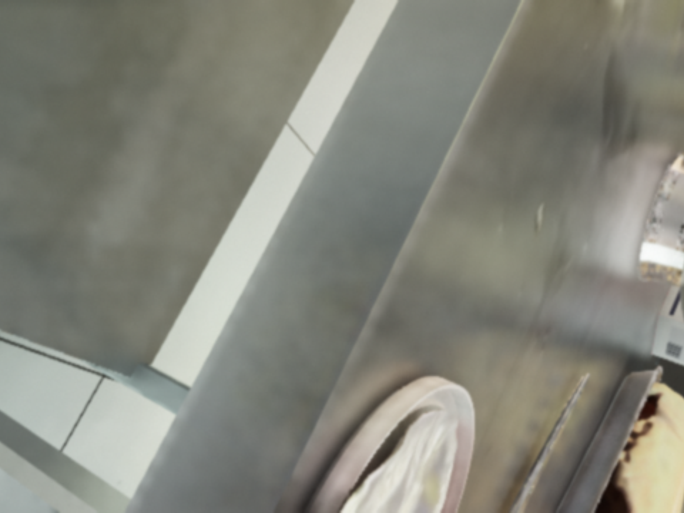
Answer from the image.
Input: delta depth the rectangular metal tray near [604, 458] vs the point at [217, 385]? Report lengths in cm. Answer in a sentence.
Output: I'd say 34.4 centimetres.
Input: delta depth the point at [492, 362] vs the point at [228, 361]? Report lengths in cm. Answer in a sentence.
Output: I'd say 8.4 centimetres.
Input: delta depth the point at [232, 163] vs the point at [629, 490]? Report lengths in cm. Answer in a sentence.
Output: I'd say 51.6 centimetres.
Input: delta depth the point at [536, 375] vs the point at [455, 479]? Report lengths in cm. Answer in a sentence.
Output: I'd say 7.8 centimetres.
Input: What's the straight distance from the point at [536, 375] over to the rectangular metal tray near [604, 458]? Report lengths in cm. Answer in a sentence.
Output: The distance is about 24.1 centimetres.
